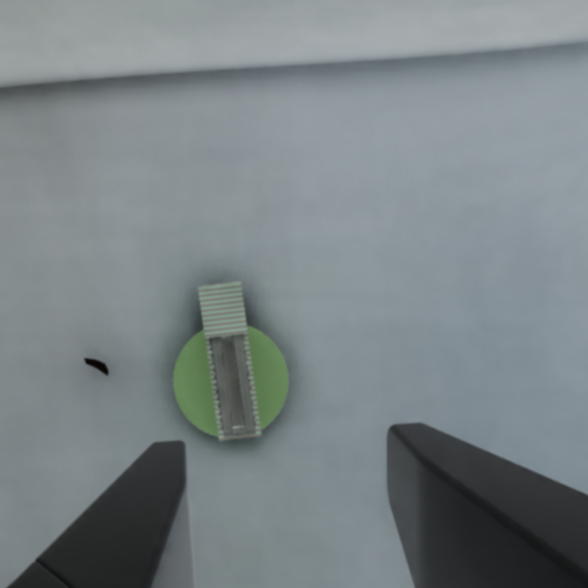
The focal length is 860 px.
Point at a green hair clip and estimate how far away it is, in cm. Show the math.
Position in the image: (224, 375)
Opposite edges: (219, 284), (237, 438)
Size in the image = sqrt((237 - 219)**2 + (438 - 284)**2) = 155 px
Real size ~ 3.4 cm
Distance = focal length * real size / size in the image = 860 * 3.4 / 155 = 18.9 cm
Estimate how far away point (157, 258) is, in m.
0.20
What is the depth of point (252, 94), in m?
0.20
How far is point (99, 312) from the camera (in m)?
0.20
